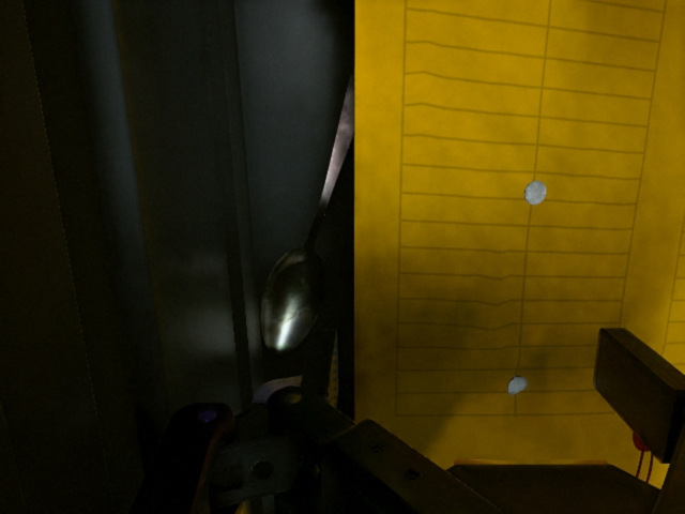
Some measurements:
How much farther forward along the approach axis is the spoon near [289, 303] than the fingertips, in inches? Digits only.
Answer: 4.0
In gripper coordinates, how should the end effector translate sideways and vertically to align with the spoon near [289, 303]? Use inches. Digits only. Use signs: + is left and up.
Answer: [3.0, -1.1]
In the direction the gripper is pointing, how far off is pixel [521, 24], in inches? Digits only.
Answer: 0.6
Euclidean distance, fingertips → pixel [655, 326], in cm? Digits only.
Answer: 9.1
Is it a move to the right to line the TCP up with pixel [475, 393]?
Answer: yes
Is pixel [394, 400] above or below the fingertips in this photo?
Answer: below
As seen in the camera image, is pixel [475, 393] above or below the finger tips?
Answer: below
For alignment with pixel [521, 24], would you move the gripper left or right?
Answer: right
